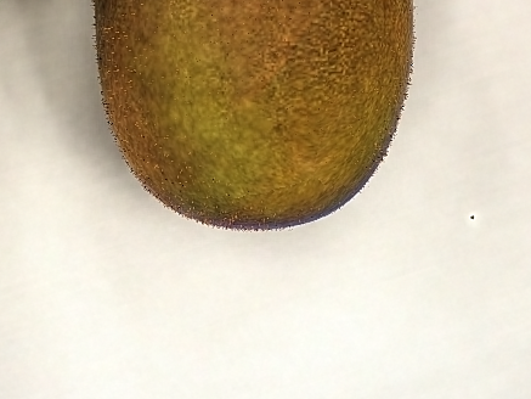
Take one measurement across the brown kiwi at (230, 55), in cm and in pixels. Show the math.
Physical size ~ 5.5 cm
Edge pixels: (96, 55), (412, 55)
Size in pixels = 412 - 96 = 316 px
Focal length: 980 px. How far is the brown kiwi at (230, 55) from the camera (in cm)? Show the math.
Depth = focal length * physical size / size in pixels = 980 * 5.5 / 316 = 17.1 cm
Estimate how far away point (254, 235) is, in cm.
21.7
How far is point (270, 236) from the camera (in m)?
0.217
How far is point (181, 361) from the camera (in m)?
0.220
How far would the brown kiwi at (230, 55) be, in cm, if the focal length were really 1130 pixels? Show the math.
Depth = focal length * physical size / size in pixels = 1130 * 5.5 / 316 = 19.7 cm
